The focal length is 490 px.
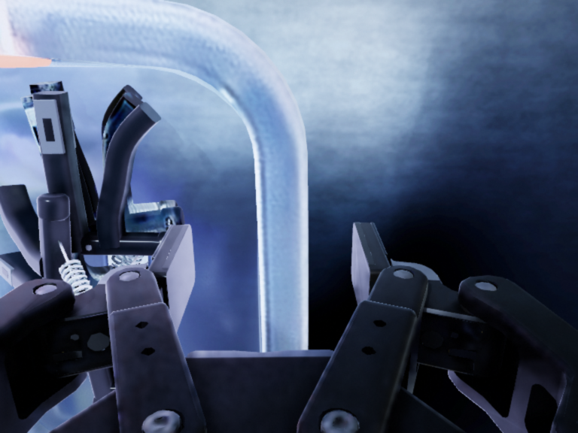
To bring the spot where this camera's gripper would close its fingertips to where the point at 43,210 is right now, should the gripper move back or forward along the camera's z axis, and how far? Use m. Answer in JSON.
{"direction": "forward", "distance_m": 0.118}

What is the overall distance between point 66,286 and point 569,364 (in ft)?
0.352

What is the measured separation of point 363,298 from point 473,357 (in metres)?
0.036

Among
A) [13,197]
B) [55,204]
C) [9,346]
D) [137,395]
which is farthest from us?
[13,197]

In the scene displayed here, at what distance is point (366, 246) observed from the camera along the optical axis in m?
0.141

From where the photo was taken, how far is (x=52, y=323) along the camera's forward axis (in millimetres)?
112

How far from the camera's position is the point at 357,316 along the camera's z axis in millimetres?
95

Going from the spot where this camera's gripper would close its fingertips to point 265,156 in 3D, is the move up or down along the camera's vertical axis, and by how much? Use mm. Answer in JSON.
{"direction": "up", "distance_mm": 29}

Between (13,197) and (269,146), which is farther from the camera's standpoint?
(13,197)

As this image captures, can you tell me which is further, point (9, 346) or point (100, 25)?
point (100, 25)

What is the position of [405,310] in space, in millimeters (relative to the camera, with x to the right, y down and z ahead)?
(23, 19, 97)

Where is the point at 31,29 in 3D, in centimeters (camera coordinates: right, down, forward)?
(-7.5, -5.4, 14.1)

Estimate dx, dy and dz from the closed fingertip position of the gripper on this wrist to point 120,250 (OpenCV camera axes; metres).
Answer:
(-0.107, 0.012, 0.155)

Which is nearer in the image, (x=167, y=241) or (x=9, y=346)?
(x=9, y=346)

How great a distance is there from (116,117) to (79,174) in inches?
2.09

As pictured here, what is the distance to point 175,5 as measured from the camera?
13.8 centimetres

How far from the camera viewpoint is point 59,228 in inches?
11.62

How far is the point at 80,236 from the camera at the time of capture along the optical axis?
32.2 cm

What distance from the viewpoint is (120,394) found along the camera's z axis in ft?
0.247

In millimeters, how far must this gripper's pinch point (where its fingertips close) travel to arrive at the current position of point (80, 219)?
201

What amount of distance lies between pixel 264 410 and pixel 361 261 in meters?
0.070

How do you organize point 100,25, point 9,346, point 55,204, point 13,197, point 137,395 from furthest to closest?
1. point 13,197
2. point 55,204
3. point 100,25
4. point 9,346
5. point 137,395

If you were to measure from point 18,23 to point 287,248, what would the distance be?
10.5cm

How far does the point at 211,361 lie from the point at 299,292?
0.262ft

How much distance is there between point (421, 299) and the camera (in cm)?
10.9

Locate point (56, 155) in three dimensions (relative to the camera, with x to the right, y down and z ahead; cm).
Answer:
(-14.3, -3.8, 30.0)

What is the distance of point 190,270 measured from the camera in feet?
0.526
